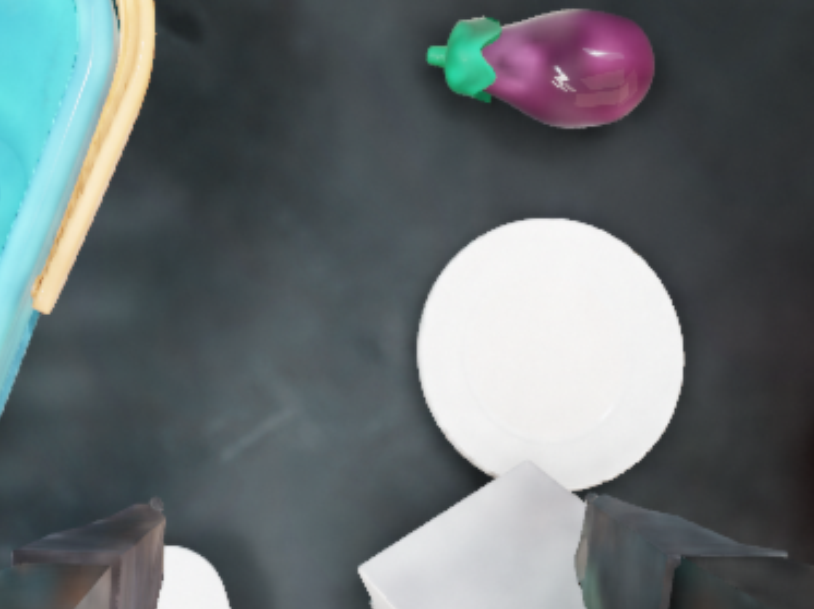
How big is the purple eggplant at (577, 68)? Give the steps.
Real size ≈ 7.2 cm
Opposite edges: (445, 68), (654, 68)
Size in pixels = 654 - 445 = 209 px
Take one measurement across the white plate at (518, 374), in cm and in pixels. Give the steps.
Real size ≈ 10.0 cm
Opposite edges: (419, 329), (682, 374)
Size in pixels = sqrt((682 - 419)^2 + (374 - 329)^2) = 267 px
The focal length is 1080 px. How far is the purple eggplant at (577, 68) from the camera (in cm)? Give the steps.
Distance = focal length * real size / size in pixels = 1080 * 7.2 / 209 = 37.2 cm
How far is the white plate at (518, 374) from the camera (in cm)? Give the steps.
Distance = focal length * real size / size in pixels = 1080 * 10.0 / 267 = 40.4 cm
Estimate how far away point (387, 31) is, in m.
0.403
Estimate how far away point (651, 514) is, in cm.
13.6
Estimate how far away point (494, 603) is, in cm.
33.0
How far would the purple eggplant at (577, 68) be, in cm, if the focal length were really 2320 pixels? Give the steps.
Distance = focal length * real size / size in pixels = 2320 * 7.2 / 209 = 79.9 cm
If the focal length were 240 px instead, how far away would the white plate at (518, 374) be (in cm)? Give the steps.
Distance = focal length * real size / size in pixels = 240 * 10.0 / 267 = 9.0 cm
